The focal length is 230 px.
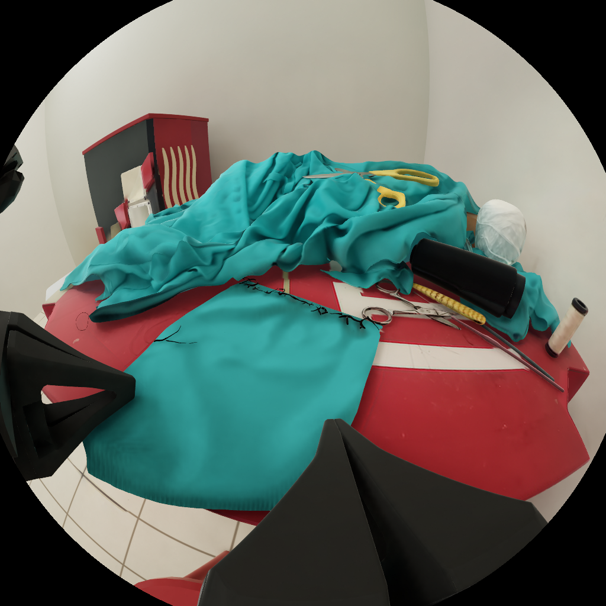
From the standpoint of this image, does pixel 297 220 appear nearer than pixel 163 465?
No

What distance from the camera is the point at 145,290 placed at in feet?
0.598

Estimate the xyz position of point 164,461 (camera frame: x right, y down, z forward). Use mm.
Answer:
(-63, 72, 72)

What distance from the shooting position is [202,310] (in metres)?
0.169

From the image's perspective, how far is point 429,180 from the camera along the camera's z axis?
0.790ft

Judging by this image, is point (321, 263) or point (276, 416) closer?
point (276, 416)

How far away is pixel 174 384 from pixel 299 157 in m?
0.387

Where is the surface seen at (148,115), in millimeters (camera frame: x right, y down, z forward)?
(-515, -626, 442)

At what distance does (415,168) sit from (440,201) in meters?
0.097

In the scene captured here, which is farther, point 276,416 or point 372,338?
point 372,338

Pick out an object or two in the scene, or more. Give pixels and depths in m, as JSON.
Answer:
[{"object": "cream thread spool", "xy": [550, 347], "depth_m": 0.117}, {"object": "silver scissors", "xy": [438, 316], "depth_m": 0.166}, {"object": "black cylinder", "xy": [483, 283], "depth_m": 0.143}, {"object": "teal cloth", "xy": [367, 279], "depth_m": 0.210}, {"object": "yellow handled scissors", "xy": [435, 180], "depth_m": 0.238}, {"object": "white ball", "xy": [502, 216], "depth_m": 0.192}]

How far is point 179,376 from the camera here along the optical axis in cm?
11.9

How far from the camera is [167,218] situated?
0.294m

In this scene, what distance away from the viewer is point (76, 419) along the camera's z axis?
0.061 m

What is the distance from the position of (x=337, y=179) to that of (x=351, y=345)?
0.232m

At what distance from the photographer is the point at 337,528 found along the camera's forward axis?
2.0cm

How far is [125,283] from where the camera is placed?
0.616ft

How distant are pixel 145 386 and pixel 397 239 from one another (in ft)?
0.732
